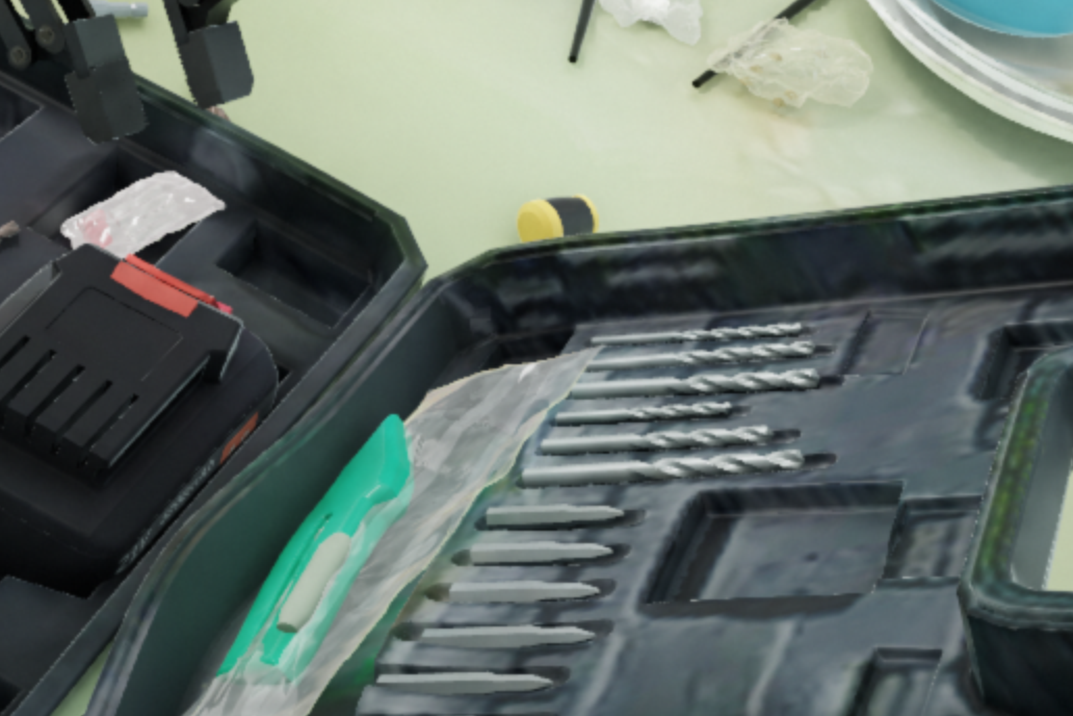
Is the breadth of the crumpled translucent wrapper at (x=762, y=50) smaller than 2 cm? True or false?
False.
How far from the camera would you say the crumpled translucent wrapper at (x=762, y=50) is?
Around 88.8 cm.
